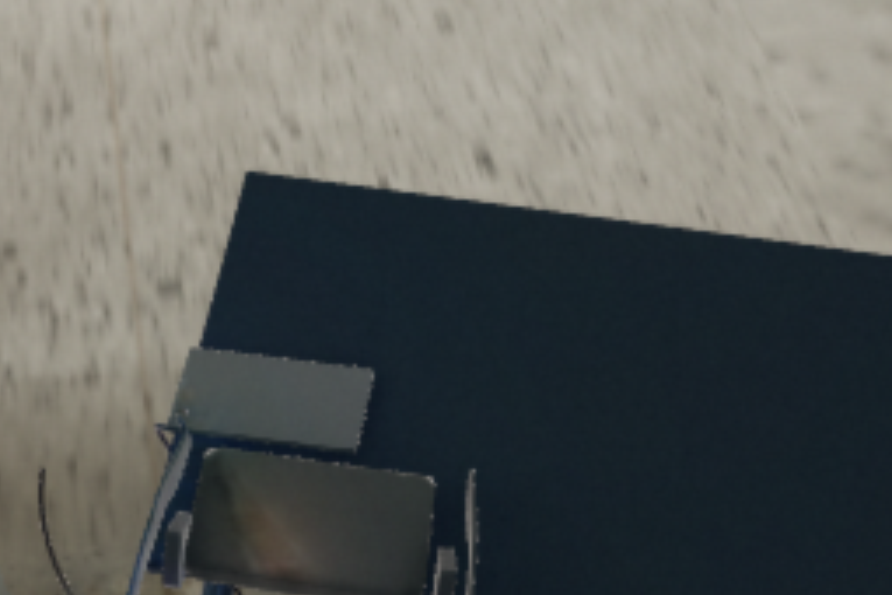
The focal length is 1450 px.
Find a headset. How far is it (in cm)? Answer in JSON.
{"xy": [257, 502], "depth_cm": 104.5}
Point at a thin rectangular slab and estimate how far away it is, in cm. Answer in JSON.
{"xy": [295, 397], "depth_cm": 114.6}
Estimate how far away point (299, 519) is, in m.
1.036
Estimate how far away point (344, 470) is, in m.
1.065
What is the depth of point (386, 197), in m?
1.275
